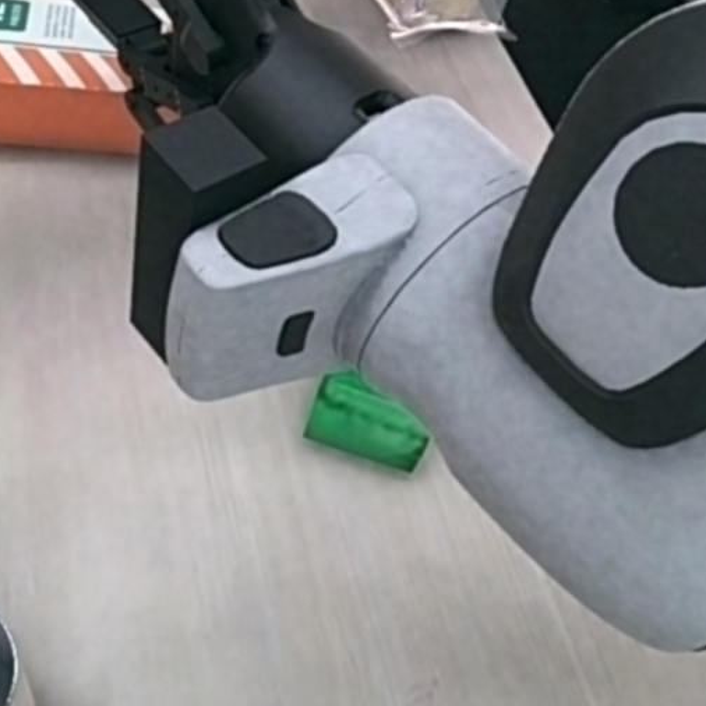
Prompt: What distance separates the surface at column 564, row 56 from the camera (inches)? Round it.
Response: approximately 35 inches

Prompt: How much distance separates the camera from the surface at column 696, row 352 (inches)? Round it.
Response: approximately 8 inches

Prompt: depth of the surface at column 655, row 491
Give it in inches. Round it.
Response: approximately 10 inches

